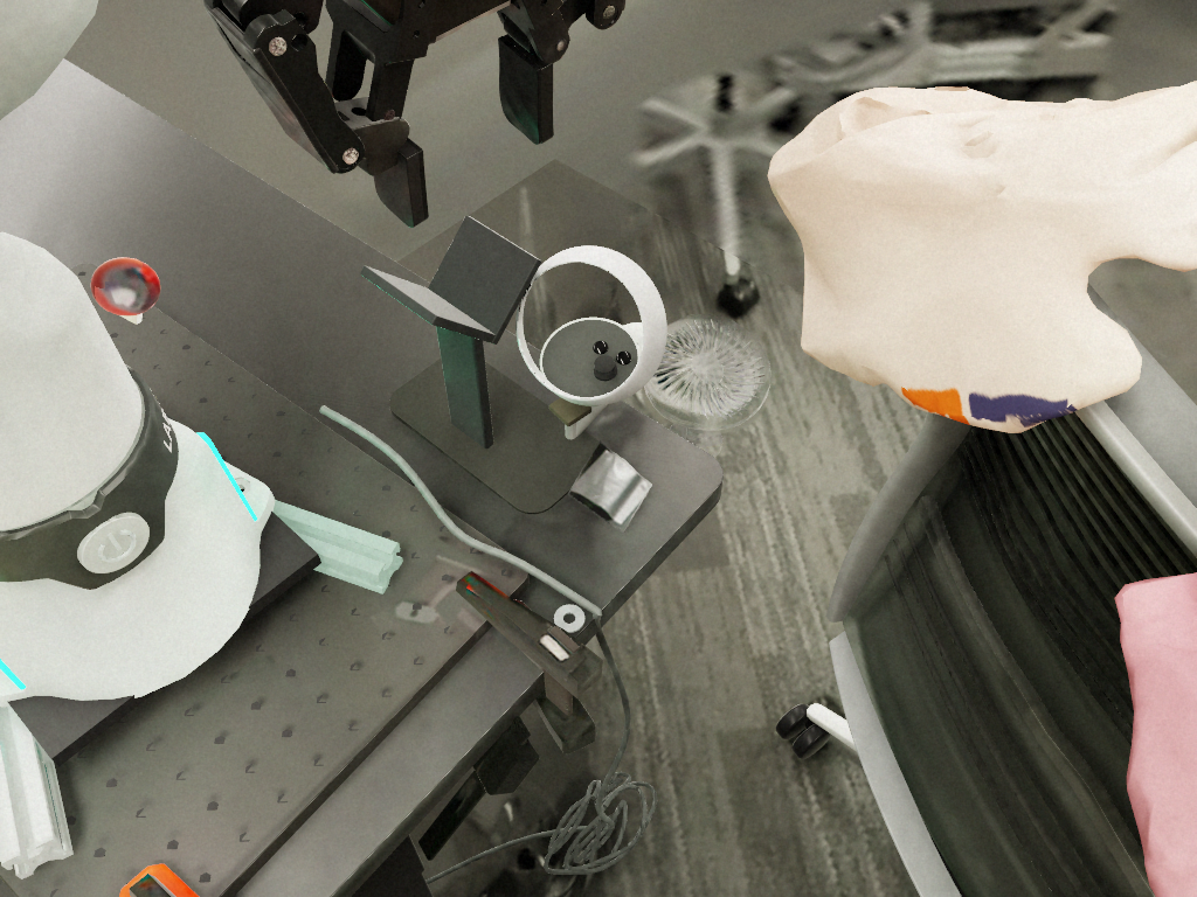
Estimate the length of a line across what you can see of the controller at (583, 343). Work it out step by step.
Physical span ≈ 9.7 cm
Endpoints: (556, 394), (629, 259)
Span in pixels = √((629 - 556)² + (394 - 259)²) = 153 px
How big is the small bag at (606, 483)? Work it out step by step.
Physical span ≈ 5.0 cm
Endpoints: (582, 467), (640, 506)
Span in pixels = √((640 - 582)² + (506 - 467)²) = 70 px
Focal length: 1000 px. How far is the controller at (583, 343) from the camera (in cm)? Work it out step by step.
Distance = focal length × physical span / span in pixels = 1000 × 9.7 / 153 = 63.4 cm
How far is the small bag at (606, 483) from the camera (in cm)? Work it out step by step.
Distance = focal length × physical span / span in pixels = 1000 × 5.0 / 70 = 71.4 cm
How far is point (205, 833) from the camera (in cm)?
52.0
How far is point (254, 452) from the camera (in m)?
0.678
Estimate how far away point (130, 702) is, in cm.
53.8
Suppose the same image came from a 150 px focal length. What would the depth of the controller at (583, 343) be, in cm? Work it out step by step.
Distance = focal length × physical span / span in pixels = 150 × 9.7 / 153 = 9.5 cm
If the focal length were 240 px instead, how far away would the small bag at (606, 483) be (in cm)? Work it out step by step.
Distance = focal length × physical span / span in pixels = 240 × 5.0 / 70 = 17.1 cm
